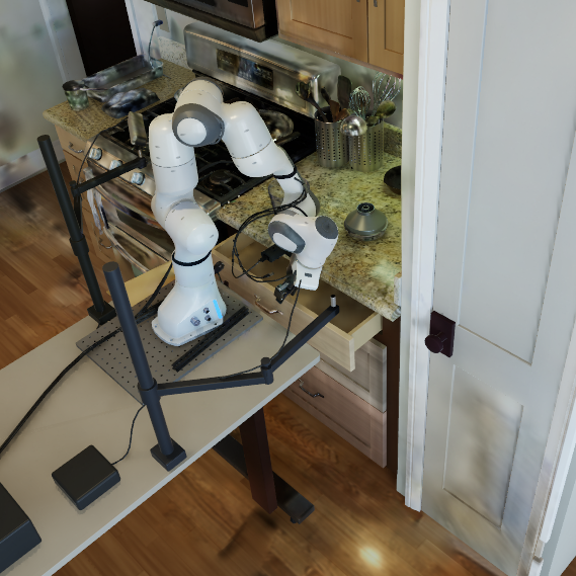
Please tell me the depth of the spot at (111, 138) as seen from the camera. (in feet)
9.5 ft

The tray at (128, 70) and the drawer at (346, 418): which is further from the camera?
the tray

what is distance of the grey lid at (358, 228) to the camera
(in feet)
7.5 ft

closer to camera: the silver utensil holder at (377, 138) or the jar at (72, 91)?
the silver utensil holder

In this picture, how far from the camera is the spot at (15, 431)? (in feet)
6.3 ft

